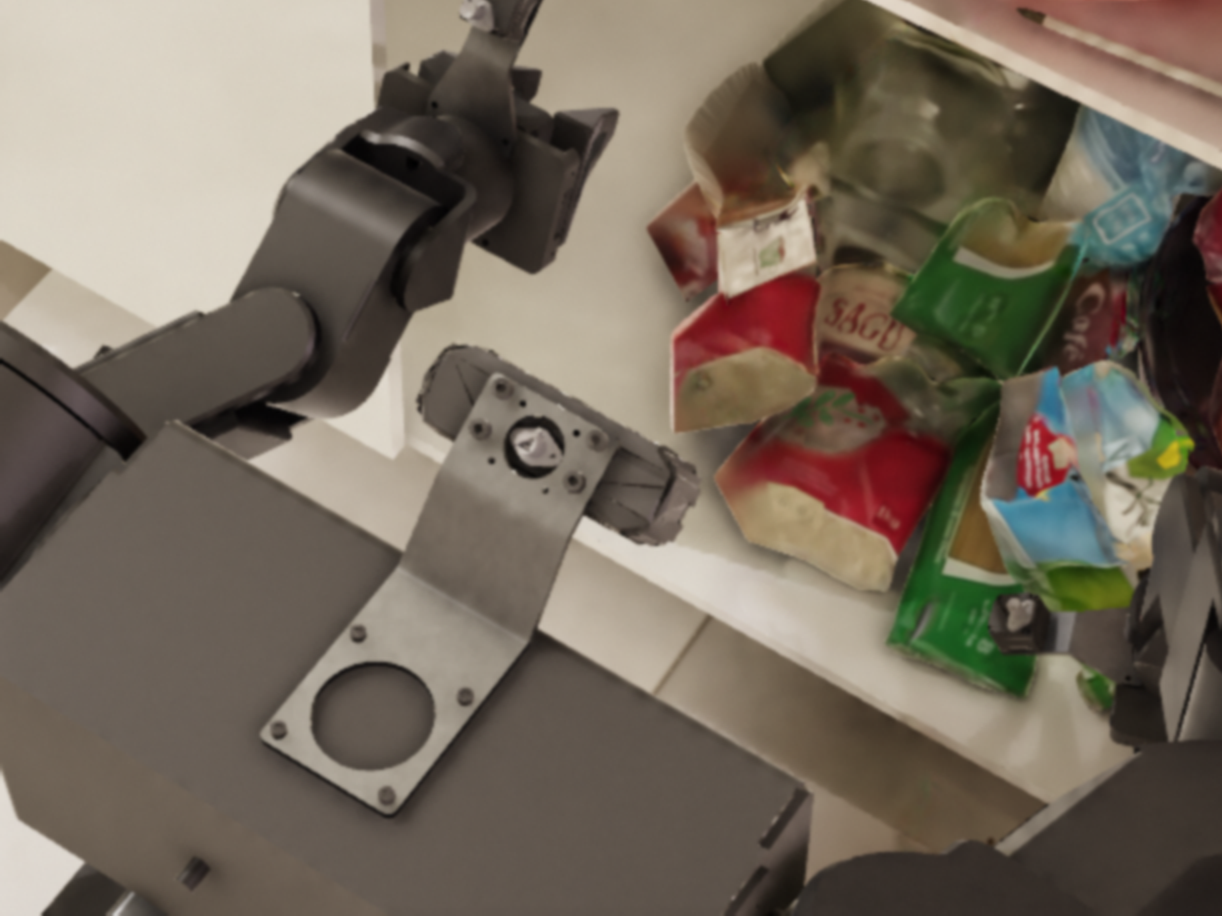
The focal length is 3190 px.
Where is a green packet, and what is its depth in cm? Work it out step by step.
Position in the image: (989, 293)
Opposite edges: (940, 240), (1055, 314)
Span in the image = sqrt((1055 - 940)^2 + (314 - 240)^2) = 137 px
Real span: about 8.1 cm
Depth = focal length * real span / span in the image = 3190 * 8.1 / 137 = 188.6 cm
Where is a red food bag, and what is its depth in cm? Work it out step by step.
Position in the image: (869, 499)
Opposite edges: (788, 553), (905, 358)
Span in the image = sqrt((905 - 788)^2 + (553 - 358)^2) = 227 px
Real span: about 13.1 cm
Depth = focal length * real span / span in the image = 3190 * 13.1 / 227 = 184.1 cm
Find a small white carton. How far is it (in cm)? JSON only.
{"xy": [795, 251], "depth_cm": 186.6}
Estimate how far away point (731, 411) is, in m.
1.816
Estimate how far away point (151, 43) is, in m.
1.718
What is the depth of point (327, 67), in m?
1.640
